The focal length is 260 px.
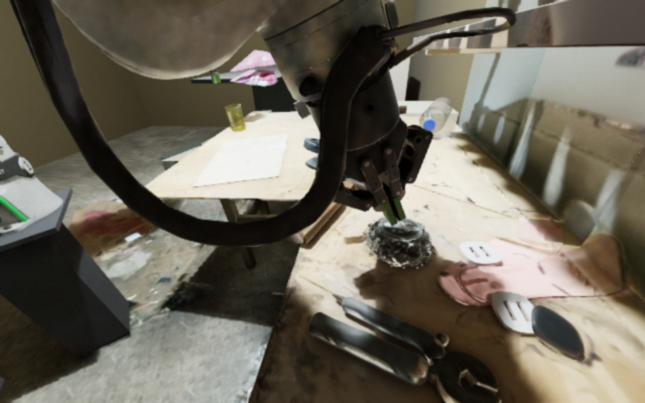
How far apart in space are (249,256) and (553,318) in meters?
0.970

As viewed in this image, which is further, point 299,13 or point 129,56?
point 299,13

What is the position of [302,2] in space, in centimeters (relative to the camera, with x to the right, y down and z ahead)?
(-1.2, -11.8, 15.6)

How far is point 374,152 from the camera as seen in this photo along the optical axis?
0.258m

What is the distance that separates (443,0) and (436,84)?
41.9 cm

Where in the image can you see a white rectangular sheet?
[261, 165]

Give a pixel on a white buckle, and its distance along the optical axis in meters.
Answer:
[521, 300], 0.270 meters

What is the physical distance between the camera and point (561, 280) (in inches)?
11.67

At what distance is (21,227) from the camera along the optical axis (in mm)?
597

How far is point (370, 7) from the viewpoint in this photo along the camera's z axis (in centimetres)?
17.0

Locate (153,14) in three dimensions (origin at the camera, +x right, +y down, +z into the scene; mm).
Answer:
(-71, -78, 110)

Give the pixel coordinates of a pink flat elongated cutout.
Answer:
[600, 271]

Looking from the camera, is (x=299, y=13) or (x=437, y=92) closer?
(x=299, y=13)

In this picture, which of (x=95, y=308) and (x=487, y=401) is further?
(x=95, y=308)

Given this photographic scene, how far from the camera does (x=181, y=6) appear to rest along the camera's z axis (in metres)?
0.112

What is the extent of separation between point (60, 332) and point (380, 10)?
1.073 meters

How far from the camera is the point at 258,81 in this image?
4.129 feet

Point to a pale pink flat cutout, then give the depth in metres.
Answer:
(547, 233), 0.372 metres

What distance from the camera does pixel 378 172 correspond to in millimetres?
272

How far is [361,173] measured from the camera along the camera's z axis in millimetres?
266

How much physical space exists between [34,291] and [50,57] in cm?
78.6
